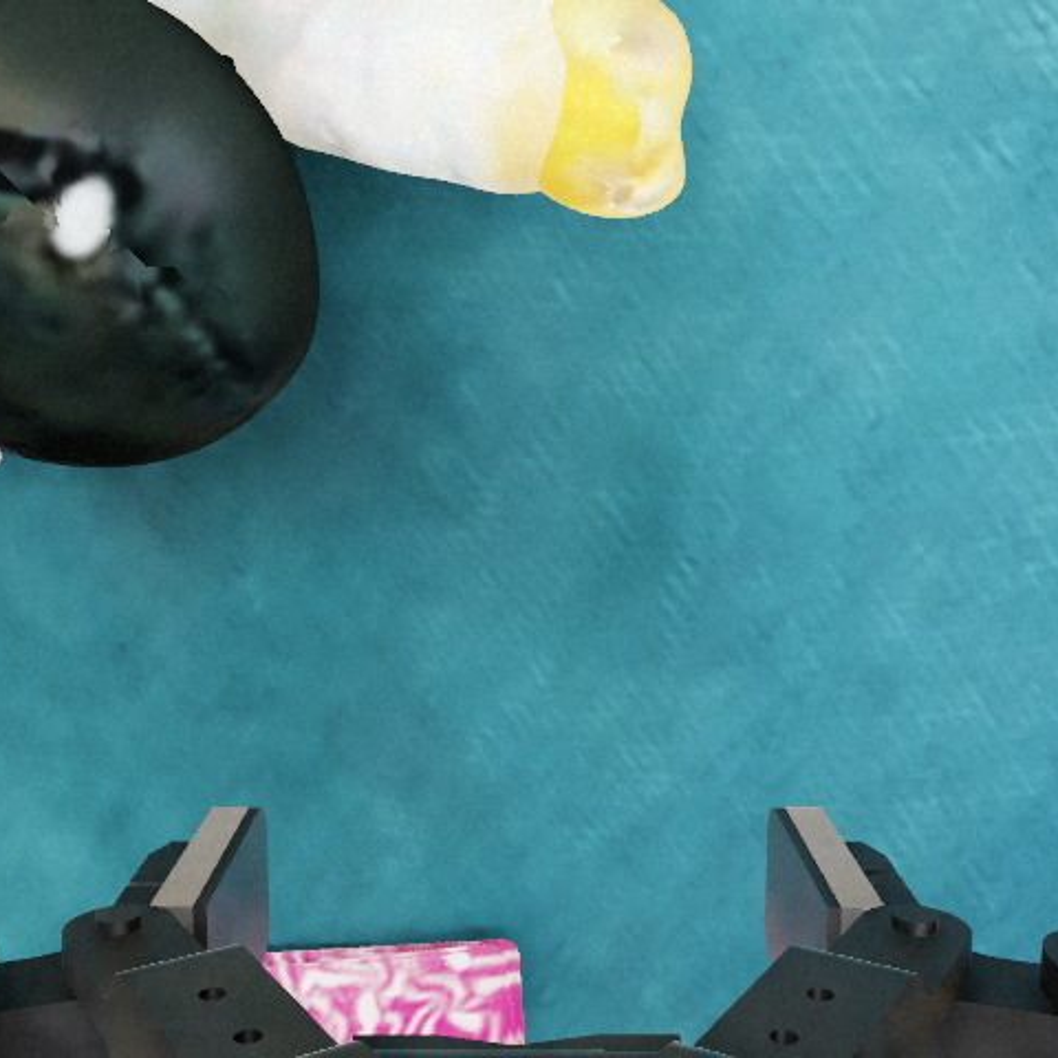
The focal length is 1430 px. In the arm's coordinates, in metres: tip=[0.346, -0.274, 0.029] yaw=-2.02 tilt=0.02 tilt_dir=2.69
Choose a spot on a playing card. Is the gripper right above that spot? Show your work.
Playing card: pixel (516, 1008)
Where the gripper would land: (517, 724)
Gap right in the image ≈ -0.001 m
Gap up in the image ≈ -0.056 m
Image right, in the arm's axes = (cos(yaw), sin(yaw)) = (cos(-2.02), sin(-2.02)) = (-0.434, -0.901)
Image up, in the arm's axes = (-sin(yaw), cos(yaw)) = (0.901, -0.434)
Move = gap right × image right + gap up × image up = -0.001 × (-0.434, -0.901) + (-0.056) × (0.901, -0.434) = (-0.050, 0.025) m
Goal = tip + move = (0.346, -0.274) + (-0.050, 0.025) = (0.296, -0.249) m
Length of the move = √((-0.050)² + 0.025²) = 0.056 m
Lined up (within 0.02 m)? 0.056 ≥ 0.02, so no
